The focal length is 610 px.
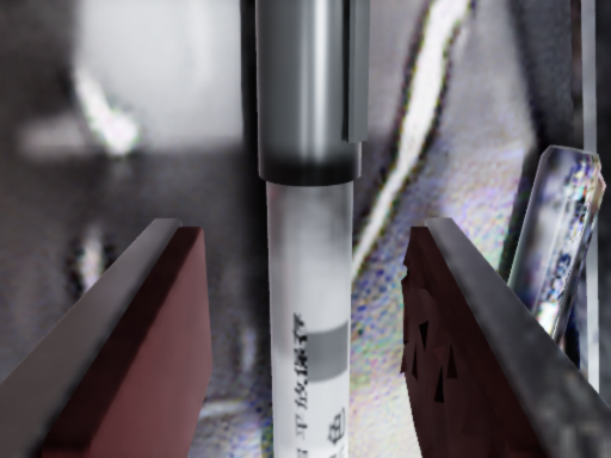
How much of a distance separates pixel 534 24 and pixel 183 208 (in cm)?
6.6

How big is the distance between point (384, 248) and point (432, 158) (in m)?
0.018

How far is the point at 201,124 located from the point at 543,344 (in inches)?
2.35

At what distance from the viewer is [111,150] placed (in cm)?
8.8

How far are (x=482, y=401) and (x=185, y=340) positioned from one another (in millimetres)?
35

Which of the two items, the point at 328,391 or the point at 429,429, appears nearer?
the point at 429,429

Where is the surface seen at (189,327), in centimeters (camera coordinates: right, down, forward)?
(-1.3, 1.1, 6.9)

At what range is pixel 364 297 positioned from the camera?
109 millimetres

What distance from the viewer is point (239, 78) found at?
0.090m

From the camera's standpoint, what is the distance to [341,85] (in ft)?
0.263

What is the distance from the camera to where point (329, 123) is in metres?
0.081

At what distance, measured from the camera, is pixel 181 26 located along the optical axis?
0.281 feet

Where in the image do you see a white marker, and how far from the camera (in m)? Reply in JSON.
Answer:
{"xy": [295, 277], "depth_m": 0.089}

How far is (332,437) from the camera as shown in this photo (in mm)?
99

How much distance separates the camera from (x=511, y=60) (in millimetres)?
104

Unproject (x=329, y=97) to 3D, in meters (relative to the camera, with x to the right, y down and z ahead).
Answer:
(0.003, -0.017, 0.080)

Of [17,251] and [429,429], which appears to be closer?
[429,429]

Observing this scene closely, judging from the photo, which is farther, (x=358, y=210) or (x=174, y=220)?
(x=358, y=210)
